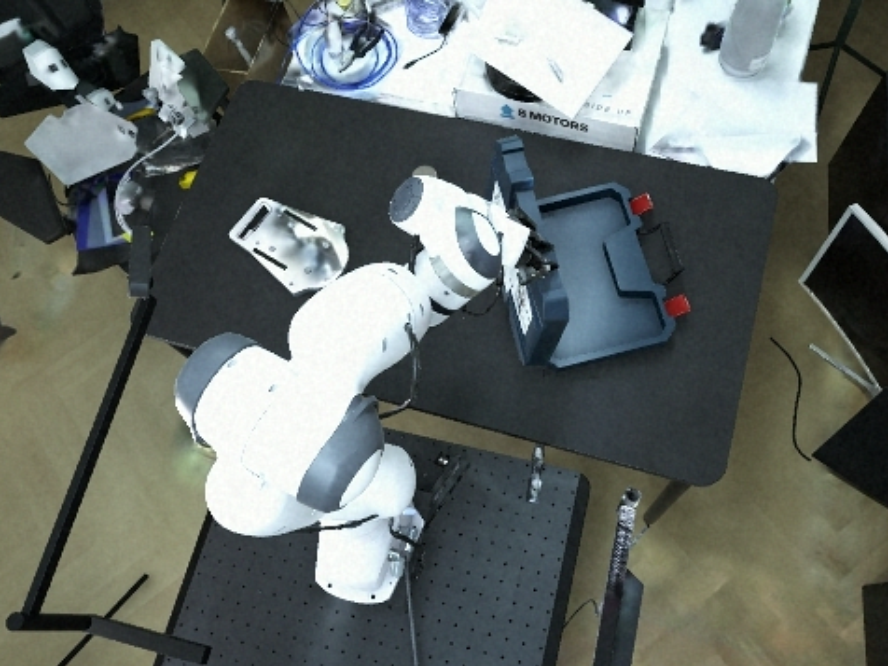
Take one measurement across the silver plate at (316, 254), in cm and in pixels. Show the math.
Physical size ≈ 16.6 cm
Edge pixels: (269, 272), (318, 216)
Apparent size = √((318 - 269)² + (272 - 216)²) = 74 px
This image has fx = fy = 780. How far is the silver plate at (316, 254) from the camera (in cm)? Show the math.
Distance from the camera = focal length × physical size / apparent size = 780 × 16.6 / 74 = 175.0 cm
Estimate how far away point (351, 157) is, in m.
1.82
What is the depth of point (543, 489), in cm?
141.9
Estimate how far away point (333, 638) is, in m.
1.36
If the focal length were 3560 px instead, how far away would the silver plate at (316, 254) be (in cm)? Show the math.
Distance from the camera = focal length × physical size / apparent size = 3560 × 16.6 / 74 = 798.6 cm
